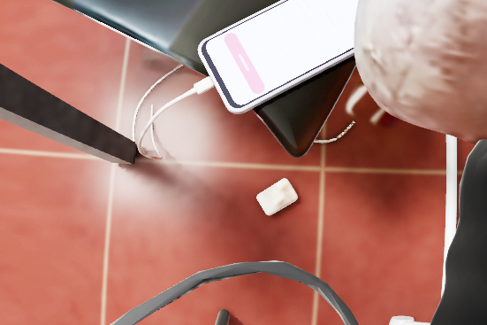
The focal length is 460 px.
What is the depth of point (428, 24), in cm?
26.6
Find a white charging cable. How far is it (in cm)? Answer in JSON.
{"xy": [208, 81], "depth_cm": 41.3}
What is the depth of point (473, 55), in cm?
25.5
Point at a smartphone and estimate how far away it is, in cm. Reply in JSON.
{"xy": [272, 42], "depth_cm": 41.1}
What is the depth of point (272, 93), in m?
0.40
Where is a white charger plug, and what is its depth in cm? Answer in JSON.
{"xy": [277, 199], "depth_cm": 79.7}
